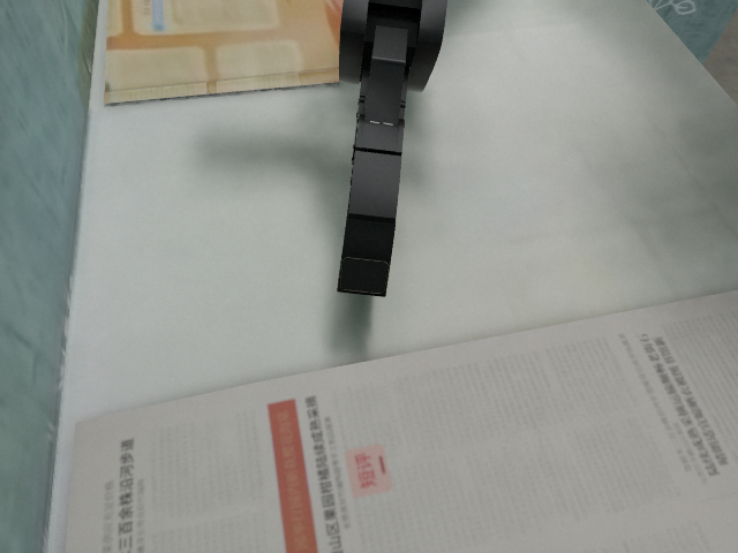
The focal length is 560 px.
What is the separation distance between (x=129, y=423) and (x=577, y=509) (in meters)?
0.258

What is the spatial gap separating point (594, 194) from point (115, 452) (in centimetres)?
38.5

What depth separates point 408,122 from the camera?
1.606 ft

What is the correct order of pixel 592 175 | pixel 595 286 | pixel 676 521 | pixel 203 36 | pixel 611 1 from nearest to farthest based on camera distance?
pixel 676 521 < pixel 595 286 < pixel 592 175 < pixel 203 36 < pixel 611 1

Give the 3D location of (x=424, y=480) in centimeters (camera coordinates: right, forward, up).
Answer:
(3.1, 31.4, -11.4)

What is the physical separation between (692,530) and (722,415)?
0.075 meters

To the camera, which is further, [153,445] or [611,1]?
[611,1]

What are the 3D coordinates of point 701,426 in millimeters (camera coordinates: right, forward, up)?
(198, 338, -89)

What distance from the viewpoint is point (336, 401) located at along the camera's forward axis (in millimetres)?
336

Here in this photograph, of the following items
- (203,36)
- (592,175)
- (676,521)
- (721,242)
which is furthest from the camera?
(203,36)

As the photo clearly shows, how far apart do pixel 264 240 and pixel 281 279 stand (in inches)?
1.48

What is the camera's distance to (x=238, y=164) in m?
0.455

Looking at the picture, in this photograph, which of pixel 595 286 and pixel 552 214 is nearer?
pixel 595 286

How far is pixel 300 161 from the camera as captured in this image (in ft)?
1.505

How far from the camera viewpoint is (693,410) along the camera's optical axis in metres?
0.343

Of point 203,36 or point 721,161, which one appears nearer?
point 721,161

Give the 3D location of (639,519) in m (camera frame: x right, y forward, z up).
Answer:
(0.147, 0.309, -0.132)

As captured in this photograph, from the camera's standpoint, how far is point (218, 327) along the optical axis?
1.218ft

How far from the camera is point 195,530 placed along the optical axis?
29.6 centimetres

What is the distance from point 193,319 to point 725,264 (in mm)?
381

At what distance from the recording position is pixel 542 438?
330mm

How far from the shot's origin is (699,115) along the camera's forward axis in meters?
0.506

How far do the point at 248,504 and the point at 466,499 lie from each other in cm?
11.9
